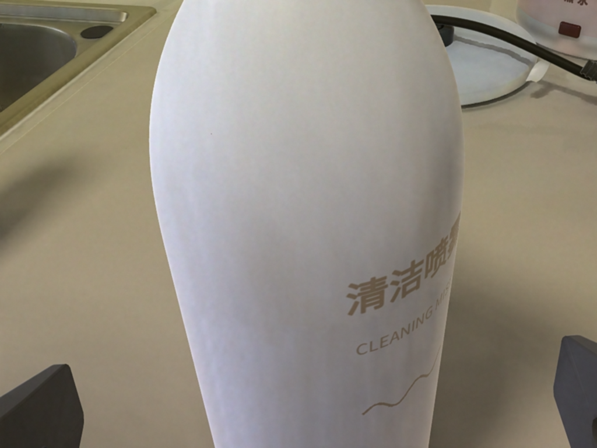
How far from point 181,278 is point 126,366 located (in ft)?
0.46

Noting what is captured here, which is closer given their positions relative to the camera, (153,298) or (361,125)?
(361,125)

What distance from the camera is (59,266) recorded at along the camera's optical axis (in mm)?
304

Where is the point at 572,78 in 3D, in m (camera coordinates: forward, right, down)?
(0.431, 0.193, -0.102)

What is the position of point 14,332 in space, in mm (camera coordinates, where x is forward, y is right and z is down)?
(271, -125, 48)

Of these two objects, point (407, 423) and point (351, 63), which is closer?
point (351, 63)

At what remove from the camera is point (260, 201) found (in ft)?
0.34

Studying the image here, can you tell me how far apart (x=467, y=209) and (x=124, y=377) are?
18.9 centimetres

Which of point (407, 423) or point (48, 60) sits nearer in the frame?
point (407, 423)

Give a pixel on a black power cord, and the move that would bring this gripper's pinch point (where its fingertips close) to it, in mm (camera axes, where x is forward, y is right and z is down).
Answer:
[585,71], offset (265, 174, -122)

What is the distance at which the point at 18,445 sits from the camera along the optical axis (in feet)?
0.30

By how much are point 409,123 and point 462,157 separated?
23 millimetres

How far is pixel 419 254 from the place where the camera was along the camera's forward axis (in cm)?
11.8

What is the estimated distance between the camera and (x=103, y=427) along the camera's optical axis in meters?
0.23

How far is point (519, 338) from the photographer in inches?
9.99

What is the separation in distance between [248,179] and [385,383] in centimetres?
6.1

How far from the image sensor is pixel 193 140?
106mm

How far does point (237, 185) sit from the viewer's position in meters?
0.10
